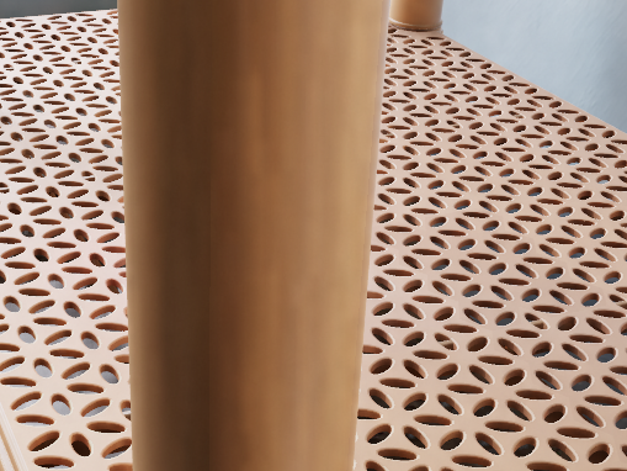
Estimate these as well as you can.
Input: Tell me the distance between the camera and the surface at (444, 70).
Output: 0.810 m
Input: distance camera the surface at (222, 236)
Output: 0.157 m
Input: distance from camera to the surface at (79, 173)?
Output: 0.623 m
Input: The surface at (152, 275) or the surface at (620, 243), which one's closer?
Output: the surface at (152, 275)
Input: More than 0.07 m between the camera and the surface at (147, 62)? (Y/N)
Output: Y
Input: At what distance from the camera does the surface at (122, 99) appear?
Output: 0.161 m
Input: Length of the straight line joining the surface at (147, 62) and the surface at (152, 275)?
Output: 0.033 m
